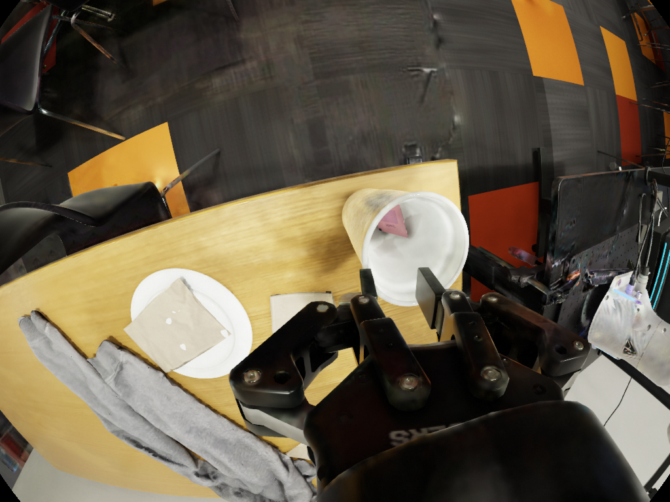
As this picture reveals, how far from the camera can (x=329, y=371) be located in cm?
40.7

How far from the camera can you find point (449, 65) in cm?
98.2

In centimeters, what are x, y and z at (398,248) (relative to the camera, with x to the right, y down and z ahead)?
(6.7, -0.3, 28.7)

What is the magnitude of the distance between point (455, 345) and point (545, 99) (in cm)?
177.2

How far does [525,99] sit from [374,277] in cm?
154.9

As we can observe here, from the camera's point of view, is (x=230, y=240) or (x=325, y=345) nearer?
(x=325, y=345)

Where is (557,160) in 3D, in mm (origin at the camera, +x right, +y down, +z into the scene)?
(1332, -542, 1221)

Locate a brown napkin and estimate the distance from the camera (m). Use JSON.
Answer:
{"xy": [164, 342], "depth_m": 0.333}

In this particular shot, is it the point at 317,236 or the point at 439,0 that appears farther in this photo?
the point at 439,0

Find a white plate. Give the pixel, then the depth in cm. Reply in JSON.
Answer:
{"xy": [235, 344], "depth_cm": 36.0}

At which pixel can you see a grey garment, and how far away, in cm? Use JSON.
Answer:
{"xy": [127, 390], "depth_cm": 35.3}

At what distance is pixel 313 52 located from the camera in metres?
0.899

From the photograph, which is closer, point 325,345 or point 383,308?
point 325,345

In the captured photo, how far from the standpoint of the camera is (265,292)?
347 millimetres

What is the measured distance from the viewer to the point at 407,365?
7.5 centimetres

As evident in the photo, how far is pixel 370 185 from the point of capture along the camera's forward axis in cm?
32.5

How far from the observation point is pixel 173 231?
302 mm

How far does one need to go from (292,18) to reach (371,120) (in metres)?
0.557

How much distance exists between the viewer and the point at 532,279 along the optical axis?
41.4cm

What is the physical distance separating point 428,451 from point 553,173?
182.5cm
